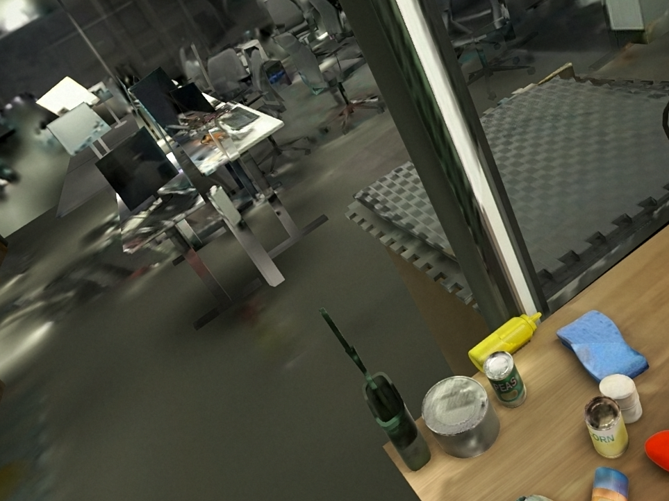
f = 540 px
The distance between the camera and the yellow label container at pixel (607, 447) comes out to 62.2 cm.
The yellow label container at pixel (607, 447) and point (403, 449) are 24.2 cm apart.
Taking depth into account, the green can at pixel (508, 386) and the grey container at pixel (464, 402) are 6.2 cm apart.
